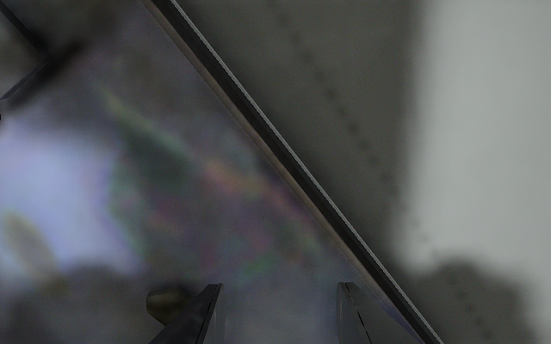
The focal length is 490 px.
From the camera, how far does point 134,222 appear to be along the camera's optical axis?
0.080m

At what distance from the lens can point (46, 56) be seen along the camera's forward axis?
2.80 inches

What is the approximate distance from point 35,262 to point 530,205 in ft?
0.273

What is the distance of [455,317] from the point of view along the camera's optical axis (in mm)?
88

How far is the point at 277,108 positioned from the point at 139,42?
0.023 m

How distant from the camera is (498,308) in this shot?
0.287 ft

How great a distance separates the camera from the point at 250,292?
84 millimetres

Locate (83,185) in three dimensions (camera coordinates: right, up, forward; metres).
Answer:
(-0.031, -0.002, 0.078)

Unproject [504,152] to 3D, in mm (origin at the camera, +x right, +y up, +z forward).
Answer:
(37, 3, 79)

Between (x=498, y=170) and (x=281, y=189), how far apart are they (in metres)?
0.036

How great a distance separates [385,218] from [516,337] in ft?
0.113

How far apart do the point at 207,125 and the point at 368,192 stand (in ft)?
0.093

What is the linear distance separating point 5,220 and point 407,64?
2.71 inches

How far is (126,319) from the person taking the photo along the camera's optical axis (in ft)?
0.280

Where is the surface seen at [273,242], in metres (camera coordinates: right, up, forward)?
(0.000, -0.012, 0.081)

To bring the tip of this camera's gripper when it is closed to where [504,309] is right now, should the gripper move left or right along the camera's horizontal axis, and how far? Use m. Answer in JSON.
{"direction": "right", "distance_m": 0.040}

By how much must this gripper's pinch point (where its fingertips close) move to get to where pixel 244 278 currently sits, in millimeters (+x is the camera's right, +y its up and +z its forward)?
(-6, 0, 10)

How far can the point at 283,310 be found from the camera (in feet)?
0.278

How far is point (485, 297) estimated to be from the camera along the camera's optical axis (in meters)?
0.087

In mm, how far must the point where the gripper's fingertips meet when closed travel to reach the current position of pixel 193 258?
18

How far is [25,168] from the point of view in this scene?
0.077m
